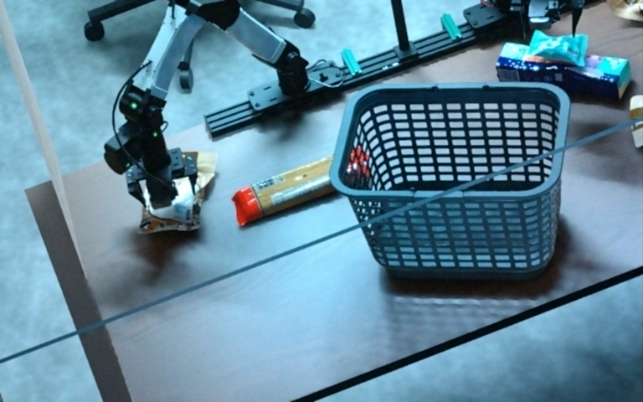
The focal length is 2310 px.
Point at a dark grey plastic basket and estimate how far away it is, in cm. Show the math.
Position in the image: (510, 90)
Opposite edges: (330, 168), (550, 84)
Size in pixels = √((550 − 330)² + (168 − 84)²) = 235 px
True size ≈ 45.3 cm
Distance from the camera = focal length × true size ÷ size in pixels = 2310 × 45.3 ÷ 235 = 445.3 cm
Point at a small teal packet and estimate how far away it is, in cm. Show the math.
Position in the image: (552, 46)
Opposite edges: (530, 44), (585, 50)
Size in pixels = √((585 − 530)² + (50 − 44)²) = 55 px
True size ≈ 11.4 cm
Distance from the camera = focal length × true size ÷ size in pixels = 2310 × 11.4 ÷ 55 = 478.8 cm
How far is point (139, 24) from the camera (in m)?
6.348
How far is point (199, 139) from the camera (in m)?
4.882
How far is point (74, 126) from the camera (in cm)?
610.3
